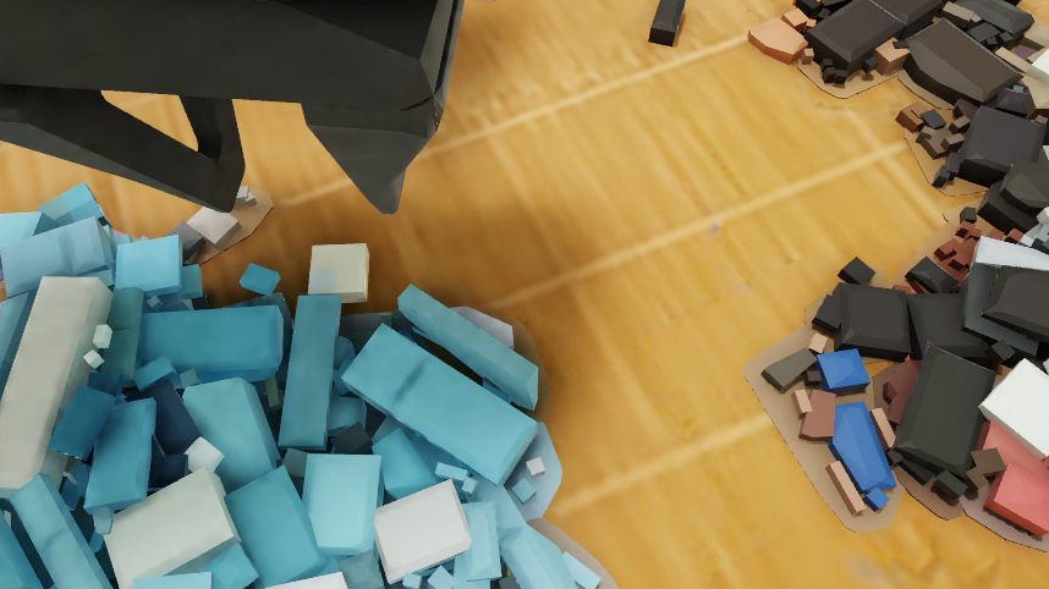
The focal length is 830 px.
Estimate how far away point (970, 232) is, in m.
0.221
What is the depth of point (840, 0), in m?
0.263
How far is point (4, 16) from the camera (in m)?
0.113
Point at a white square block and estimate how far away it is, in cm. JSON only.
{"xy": [334, 262], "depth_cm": 22.8}
